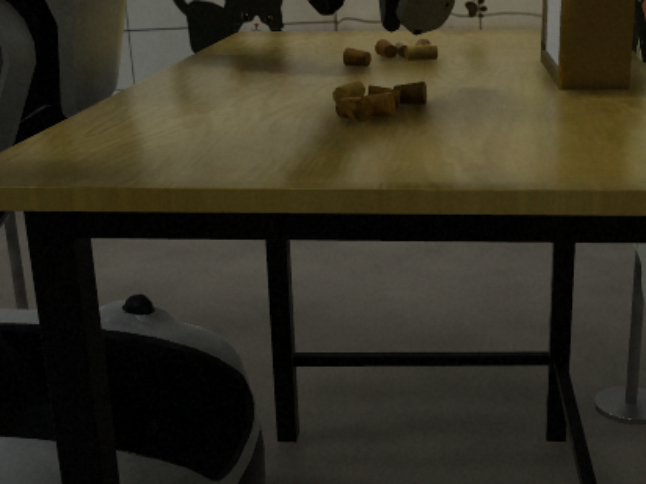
the tall brown box near (577, 52) camera distance	1.002 m
front-most of pixel (389, 267), the brown cork near (353, 105)	the brown cork near (353, 105)
depth to pixel (546, 279)	2.553 m
